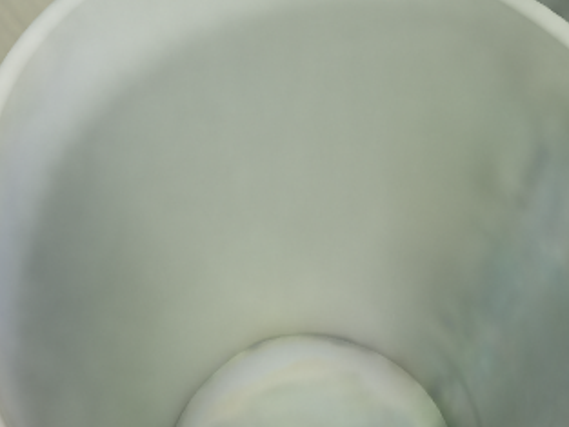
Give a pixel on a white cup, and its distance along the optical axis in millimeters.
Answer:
(239,128), 155 millimeters

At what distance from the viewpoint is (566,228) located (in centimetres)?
13.0

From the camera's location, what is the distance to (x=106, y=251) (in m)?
0.147

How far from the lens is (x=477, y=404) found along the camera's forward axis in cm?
17.4

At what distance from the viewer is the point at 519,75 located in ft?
0.410

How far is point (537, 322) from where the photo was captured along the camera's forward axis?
0.473 feet

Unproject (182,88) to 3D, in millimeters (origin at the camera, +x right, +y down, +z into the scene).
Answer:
(-16, -20, 144)

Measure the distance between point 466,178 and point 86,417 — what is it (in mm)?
68

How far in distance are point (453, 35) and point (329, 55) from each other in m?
0.022

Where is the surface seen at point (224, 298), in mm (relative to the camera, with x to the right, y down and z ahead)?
(-12, 17, 186)

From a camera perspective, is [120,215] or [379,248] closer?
[120,215]

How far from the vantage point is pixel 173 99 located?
0.473 feet

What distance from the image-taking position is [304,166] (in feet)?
0.535

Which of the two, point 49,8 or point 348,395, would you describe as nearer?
point 49,8

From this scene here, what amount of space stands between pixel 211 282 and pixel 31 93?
2.78 inches

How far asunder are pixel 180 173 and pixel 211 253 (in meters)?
0.024

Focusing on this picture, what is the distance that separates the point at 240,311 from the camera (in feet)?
0.630
